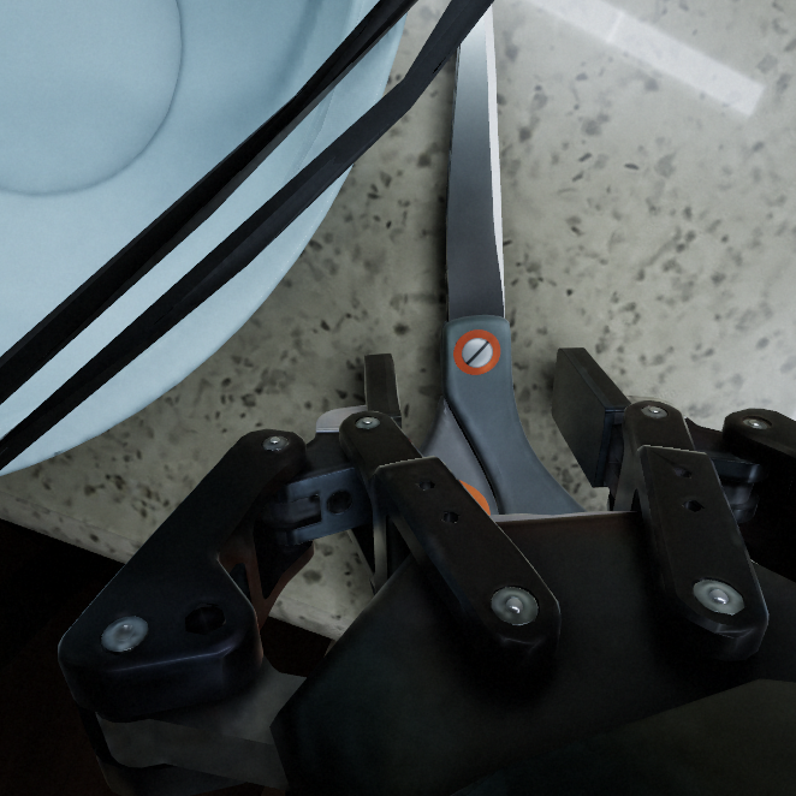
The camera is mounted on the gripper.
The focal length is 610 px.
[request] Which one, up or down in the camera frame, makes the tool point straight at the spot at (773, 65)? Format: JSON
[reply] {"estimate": "up"}
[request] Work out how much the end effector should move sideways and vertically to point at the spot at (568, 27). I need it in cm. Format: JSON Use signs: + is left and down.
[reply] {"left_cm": -2.5, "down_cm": -8.7}
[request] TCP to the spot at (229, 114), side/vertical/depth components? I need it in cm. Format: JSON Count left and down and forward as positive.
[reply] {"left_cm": 6.0, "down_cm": -6.7, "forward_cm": 0.7}
